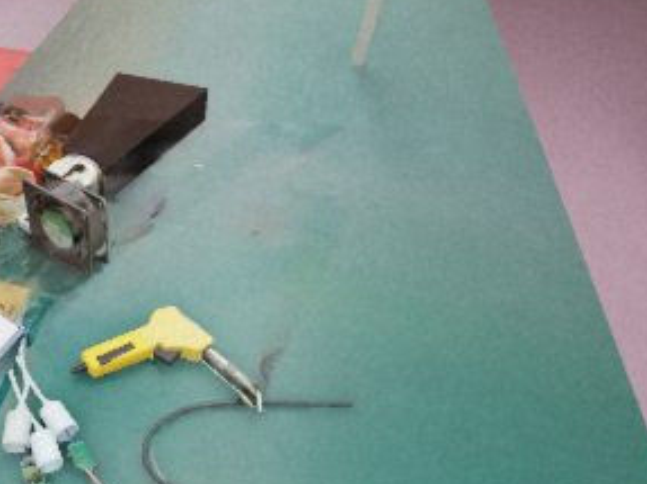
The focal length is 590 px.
The surface at x=253, y=124 appears at a camera distance of 119.7 cm.
Relative to the camera, the surface at x=512, y=273 sits at a depth of 101.3 cm.
Measured from the camera, the closer of the surface at x=346, y=332 and the surface at x=50, y=73 is the surface at x=346, y=332.
